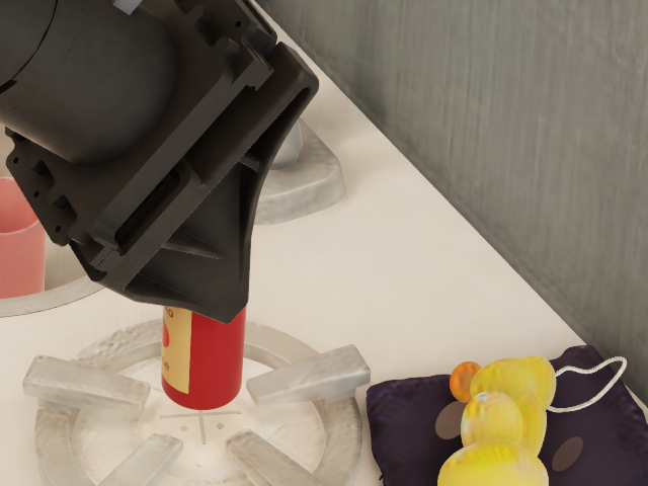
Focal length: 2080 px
What is the depth value of the yellow toy seen at <500, 434>?
[a] 80 centimetres [b] 140 centimetres
a
I want to know how far the spot at pixel <153, 65> is from the camera.
[a] 17 centimetres [b] 34 centimetres [c] 67 centimetres
c
Does the spot at pixel <347, 482> fall at a range of less than 100 centimetres from the camera?
[a] No [b] Yes
b
